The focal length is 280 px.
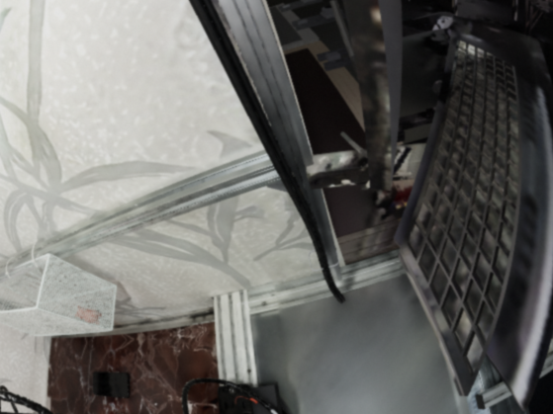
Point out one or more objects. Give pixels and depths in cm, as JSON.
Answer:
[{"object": "white wire mesh basket", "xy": [27, 317], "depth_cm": 35.6}]

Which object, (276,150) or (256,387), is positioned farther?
(256,387)

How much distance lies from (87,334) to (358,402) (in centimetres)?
86.0

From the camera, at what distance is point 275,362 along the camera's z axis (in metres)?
0.525

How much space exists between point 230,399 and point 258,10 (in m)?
0.611

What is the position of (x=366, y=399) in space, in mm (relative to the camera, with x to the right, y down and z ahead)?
(174, 365, 429)

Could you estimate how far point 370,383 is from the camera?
44.6cm

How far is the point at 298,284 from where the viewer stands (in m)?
0.615

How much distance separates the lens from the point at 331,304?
56.6 centimetres

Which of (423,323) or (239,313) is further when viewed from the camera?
(239,313)

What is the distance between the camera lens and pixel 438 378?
15.96 inches

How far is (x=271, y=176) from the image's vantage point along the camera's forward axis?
1.063 ft

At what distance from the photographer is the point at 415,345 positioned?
1.511 feet

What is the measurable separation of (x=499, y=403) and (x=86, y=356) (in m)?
1.054

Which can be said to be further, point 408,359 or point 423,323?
point 423,323

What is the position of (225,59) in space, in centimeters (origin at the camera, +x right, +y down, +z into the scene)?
(-3.9, -11.4, 19.4)

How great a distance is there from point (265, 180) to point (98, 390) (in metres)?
0.753

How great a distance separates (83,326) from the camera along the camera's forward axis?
40.6cm
